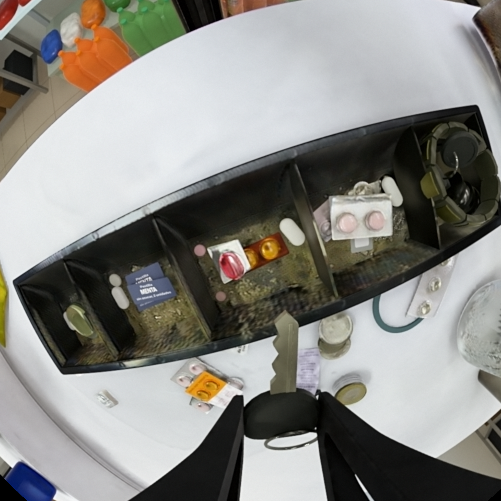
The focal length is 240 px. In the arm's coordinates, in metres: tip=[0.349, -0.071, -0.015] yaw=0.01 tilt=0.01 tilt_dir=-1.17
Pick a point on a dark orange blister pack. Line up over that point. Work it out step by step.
Dark orange blister pack: pixel (278, 246)
Going straight down, the gripper lands at: (269, 311)
Error right in the image ~ 0.003 m
Error up in the image ~ 0.043 m
Image right, in the arm's axes = (cos(yaw), sin(yaw)) = (cos(0.01), sin(0.01)) = (1.000, 0.010)
Image up, in the arm's axes = (-sin(yaw), cos(yaw)) = (-0.010, 1.000)
Move = error right * image right + error up * image up = 0.003 * (1.000, 0.010) + 0.043 * (-0.010, 1.000) = (0.003, 0.043) m
Target = tip + move = (0.349, -0.071) + (0.003, 0.043) = (0.352, -0.028) m
Length of the move = sqrt(0.003**2 + 0.043**2) = 0.043 m
Lined up before moving (within 0.02 m)? 0.043 >= 0.02, so no
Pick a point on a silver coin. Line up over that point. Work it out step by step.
Silver coin: pixel (340, 334)
Going straight down, the gripper lands at: (269, 311)
Error right in the image ~ 0.046 m
Error up in the image ~ -0.015 m
Image right, in the arm's axes = (cos(yaw), sin(yaw)) = (cos(0.01), sin(0.01)) = (1.000, 0.010)
Image up, in the arm's axes = (-sin(yaw), cos(yaw)) = (-0.010, 1.000)
Move = error right * image right + error up * image up = 0.046 * (1.000, 0.010) + (-0.015) * (-0.010, 1.000) = (0.046, -0.015) m
Target = tip + move = (0.349, -0.071) + (0.046, -0.015) = (0.395, -0.086) m
Length of the move = sqrt(0.046**2 + (-0.015)**2) = 0.048 m
Lined up before moving (within 0.02 m)? 0.048 >= 0.02, so no
